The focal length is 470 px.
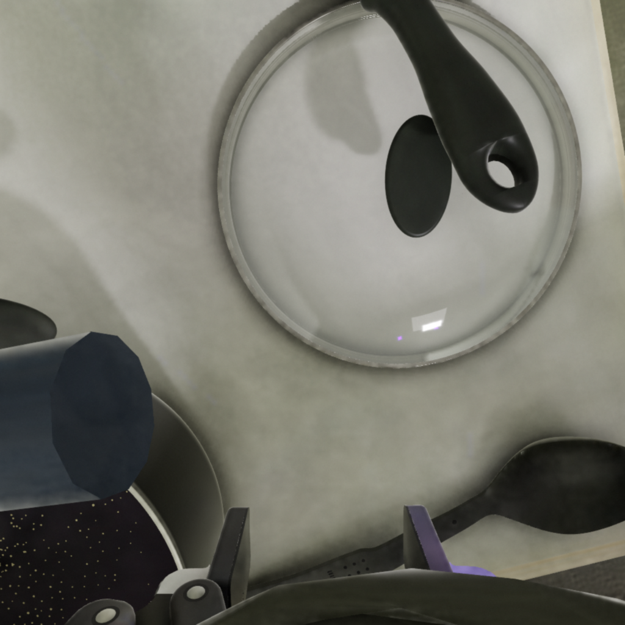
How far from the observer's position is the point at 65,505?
33.0 cm

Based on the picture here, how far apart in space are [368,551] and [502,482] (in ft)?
0.339

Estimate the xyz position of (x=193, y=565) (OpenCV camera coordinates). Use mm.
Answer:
(-61, 129, 238)

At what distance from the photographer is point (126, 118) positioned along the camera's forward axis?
0.302 metres

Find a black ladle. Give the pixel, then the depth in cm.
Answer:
(567, 477), 33.0 cm

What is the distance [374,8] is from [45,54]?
209mm

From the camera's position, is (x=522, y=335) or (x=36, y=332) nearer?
(x=36, y=332)

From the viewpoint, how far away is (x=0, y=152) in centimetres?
30.3

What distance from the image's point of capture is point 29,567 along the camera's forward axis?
334 millimetres

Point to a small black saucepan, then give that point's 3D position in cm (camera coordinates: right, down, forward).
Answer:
[476, 118], at (7.2, -8.4, 20.4)

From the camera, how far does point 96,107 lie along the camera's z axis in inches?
11.84

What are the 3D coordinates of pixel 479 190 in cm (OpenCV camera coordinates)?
(7.4, -5.4, 20.8)

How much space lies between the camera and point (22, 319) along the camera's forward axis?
0.685 ft

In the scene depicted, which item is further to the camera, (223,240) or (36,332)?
(223,240)

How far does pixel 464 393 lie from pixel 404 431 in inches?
1.95

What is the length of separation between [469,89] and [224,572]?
0.208m

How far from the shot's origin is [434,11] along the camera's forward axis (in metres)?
0.221

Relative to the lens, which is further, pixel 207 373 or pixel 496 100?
pixel 207 373

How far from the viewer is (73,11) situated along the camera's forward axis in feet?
0.963
